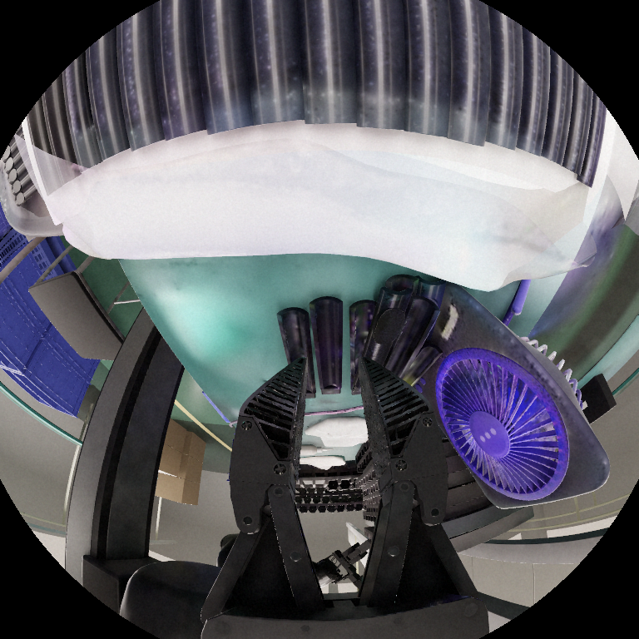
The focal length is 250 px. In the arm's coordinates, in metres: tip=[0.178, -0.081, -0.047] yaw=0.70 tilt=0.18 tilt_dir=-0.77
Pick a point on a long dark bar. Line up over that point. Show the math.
Long dark bar: at (330, 352)
Spot straight below the gripper: (330, 315)
Gap right in the image ≈ 0.002 m
Gap up in the image ≈ -0.045 m
Image right, in the arm's axes = (cos(yaw), sin(yaw)) = (cos(0.70), sin(0.70)) = (0.765, 0.644)
Image up, in the arm's axes = (-sin(yaw), cos(yaw)) = (-0.644, 0.765)
Move = gap right * image right + gap up * image up = 0.002 * (0.765, 0.644) + (-0.045) * (-0.644, 0.765) = (0.031, -0.033) m
Goal = tip + move = (0.178, -0.081) + (0.031, -0.033) = (0.209, -0.114) m
Distance to move = sqrt(0.031^2 + (-0.033)^2) = 0.045 m
Lined up before moving (within 0.02 m)? 0.045 >= 0.02, so no
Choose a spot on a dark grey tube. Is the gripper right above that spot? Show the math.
Dark grey tube: at (113, 141)
Spot straight below the gripper: (330, 315)
Gap right in the image ≈ -0.112 m
Gap up in the image ≈ 0.135 m
Image right, in the arm's axes = (cos(yaw), sin(yaw)) = (cos(0.70), sin(0.70)) = (0.765, 0.644)
Image up, in the arm's axes = (-sin(yaw), cos(yaw)) = (-0.644, 0.765)
Move = gap right * image right + gap up * image up = -0.112 * (0.765, 0.644) + 0.135 * (-0.644, 0.765) = (-0.173, 0.031) m
Goal = tip + move = (0.178, -0.081) + (-0.173, 0.031) = (0.005, -0.050) m
Distance to move = sqrt((-0.173)^2 + 0.031^2) = 0.176 m
Lined up (within 0.02 m)? 0.176 >= 0.02, so no
